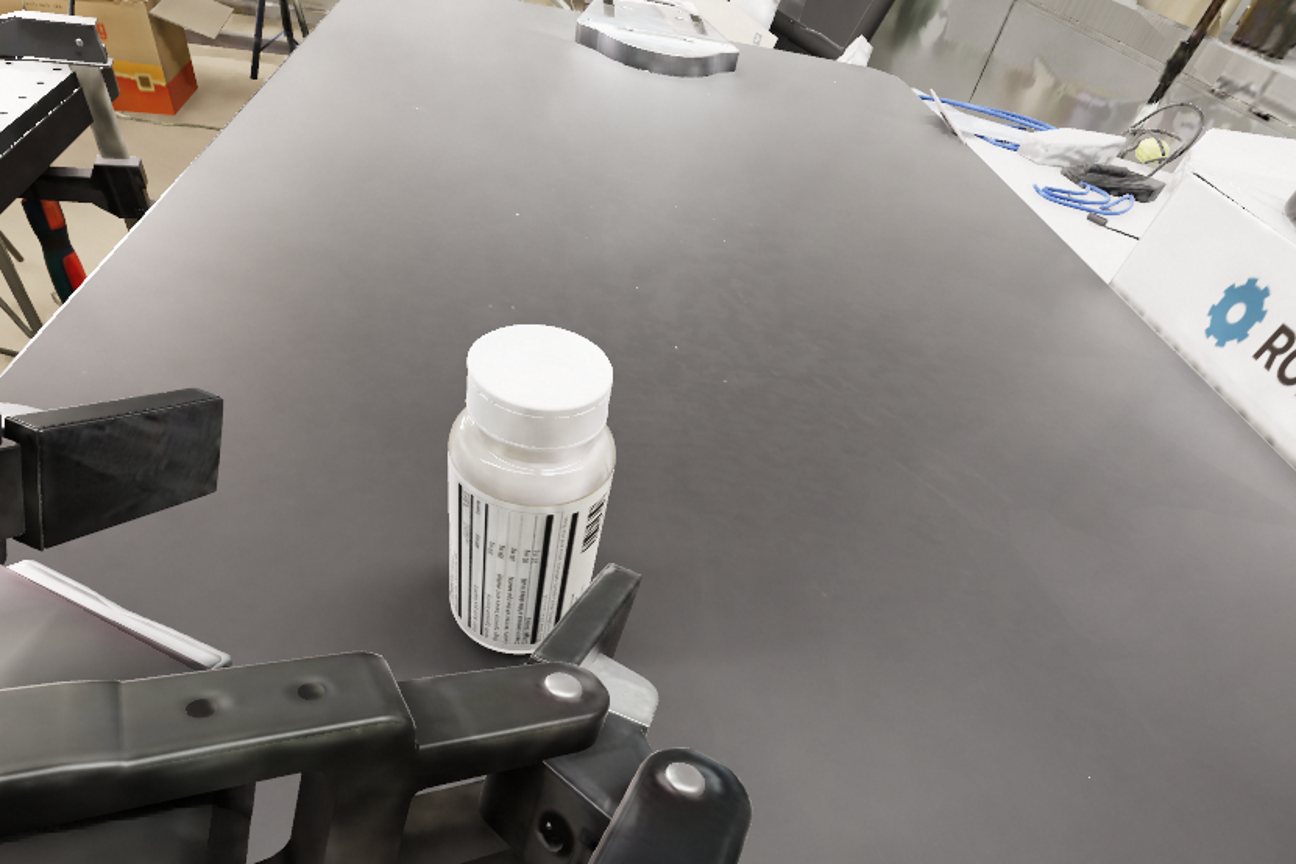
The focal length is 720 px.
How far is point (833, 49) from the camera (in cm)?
138.2
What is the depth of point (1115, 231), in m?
0.749
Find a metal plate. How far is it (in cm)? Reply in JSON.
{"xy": [665, 39], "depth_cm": 80.5}
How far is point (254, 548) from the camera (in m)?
0.270
